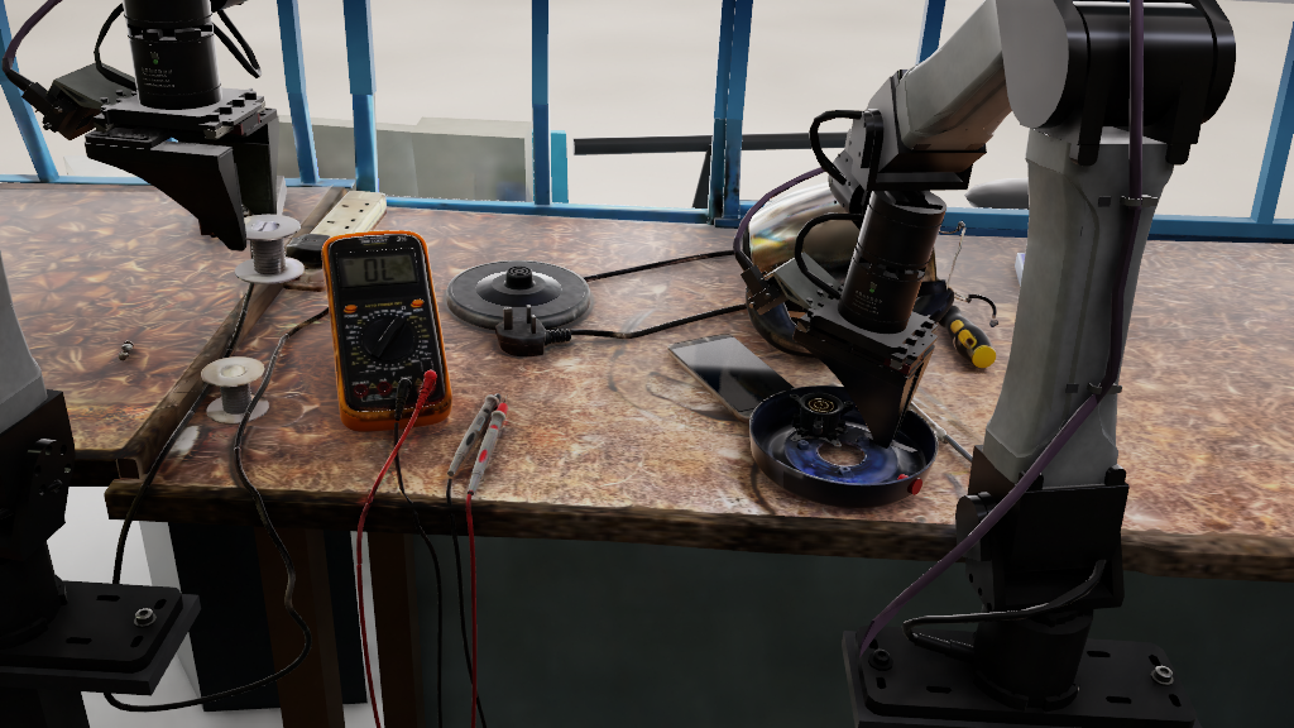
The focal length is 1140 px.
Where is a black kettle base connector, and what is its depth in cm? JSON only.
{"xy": [824, 408], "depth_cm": 95.4}
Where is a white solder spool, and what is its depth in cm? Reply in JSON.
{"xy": [264, 235], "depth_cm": 85.4}
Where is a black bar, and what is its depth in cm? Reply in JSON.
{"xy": [689, 144], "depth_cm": 184.5}
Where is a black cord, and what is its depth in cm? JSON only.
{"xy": [253, 405], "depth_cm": 95.3}
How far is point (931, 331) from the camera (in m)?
0.927
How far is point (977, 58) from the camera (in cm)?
69.3
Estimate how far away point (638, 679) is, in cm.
173.3
